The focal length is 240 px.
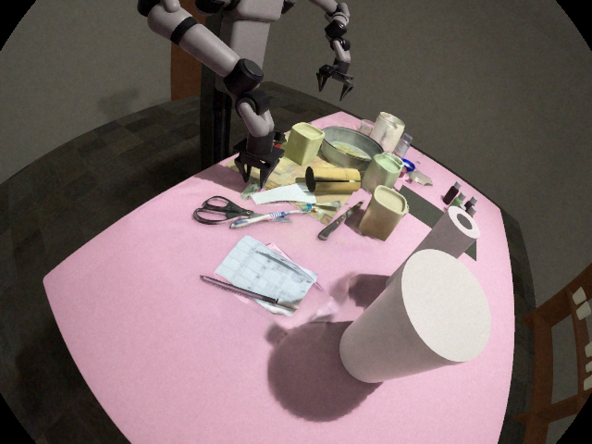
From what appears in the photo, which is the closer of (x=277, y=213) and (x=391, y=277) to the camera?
(x=391, y=277)

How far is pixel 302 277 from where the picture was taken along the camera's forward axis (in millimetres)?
426

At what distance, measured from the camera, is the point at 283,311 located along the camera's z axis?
37.4 cm

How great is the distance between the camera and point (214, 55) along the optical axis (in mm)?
339

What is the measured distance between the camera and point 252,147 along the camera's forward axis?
0.467 m

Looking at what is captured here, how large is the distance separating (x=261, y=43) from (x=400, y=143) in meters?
0.671

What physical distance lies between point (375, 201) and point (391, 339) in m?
0.326

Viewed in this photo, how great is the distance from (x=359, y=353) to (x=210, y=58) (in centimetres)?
54.3

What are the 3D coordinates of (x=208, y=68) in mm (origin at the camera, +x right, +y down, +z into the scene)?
(-340, -596, 738)

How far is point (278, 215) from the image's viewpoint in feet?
1.663

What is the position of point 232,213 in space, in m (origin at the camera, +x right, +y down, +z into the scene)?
(-0.135, -0.019, 0.491)

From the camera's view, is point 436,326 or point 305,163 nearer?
point 436,326

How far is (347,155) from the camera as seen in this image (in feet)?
2.238

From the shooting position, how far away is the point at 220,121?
3.029 ft

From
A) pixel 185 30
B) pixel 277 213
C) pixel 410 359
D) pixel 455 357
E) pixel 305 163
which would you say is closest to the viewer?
pixel 455 357

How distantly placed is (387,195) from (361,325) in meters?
0.334

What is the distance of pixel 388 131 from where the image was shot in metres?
0.844
